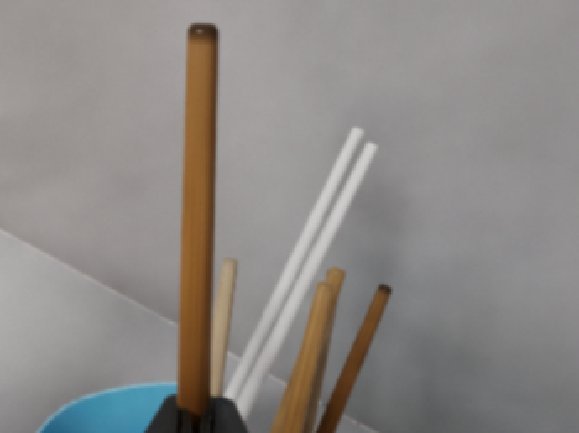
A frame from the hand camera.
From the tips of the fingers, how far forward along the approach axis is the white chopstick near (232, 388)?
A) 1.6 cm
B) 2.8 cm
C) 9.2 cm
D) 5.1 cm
C

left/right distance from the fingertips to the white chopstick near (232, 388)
right: 1.0 cm

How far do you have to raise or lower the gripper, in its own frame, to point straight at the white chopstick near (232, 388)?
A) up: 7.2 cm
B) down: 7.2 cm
B

